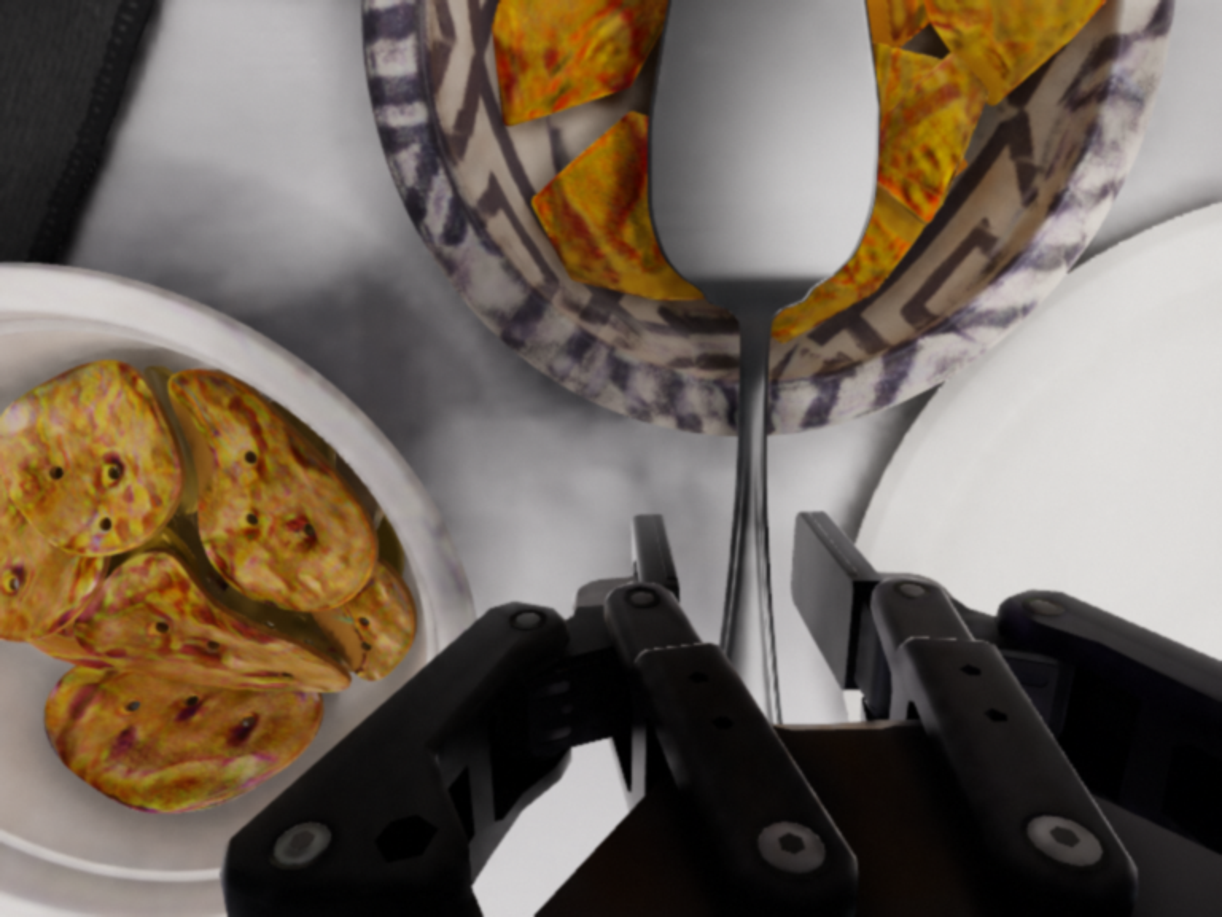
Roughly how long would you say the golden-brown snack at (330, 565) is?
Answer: 58 millimeters
